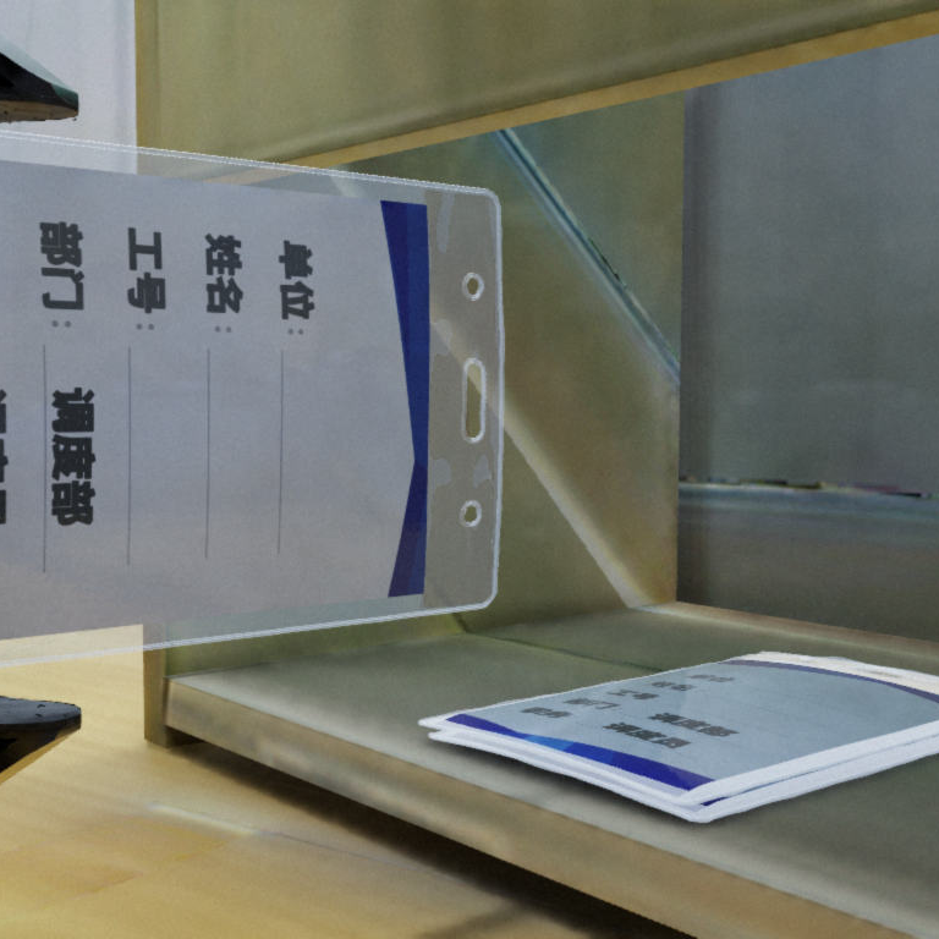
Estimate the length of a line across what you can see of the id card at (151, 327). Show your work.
Actual size ≈ 7.5 cm
Opposite edges: (148, 148), (158, 649)
Apparent size = √((158 − 148)² + (649 − 148)²) = 501 px
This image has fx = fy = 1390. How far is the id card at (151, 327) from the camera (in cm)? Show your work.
Distance from the camera = focal length × actual size / apparent size = 1390 × 7.5 / 501 = 20.8 cm
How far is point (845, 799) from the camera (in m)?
0.249
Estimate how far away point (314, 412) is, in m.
0.222
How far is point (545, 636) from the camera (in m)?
0.410
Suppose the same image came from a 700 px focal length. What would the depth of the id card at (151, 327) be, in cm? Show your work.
Distance from the camera = focal length × actual size / apparent size = 700 × 7.5 / 501 = 10.5 cm
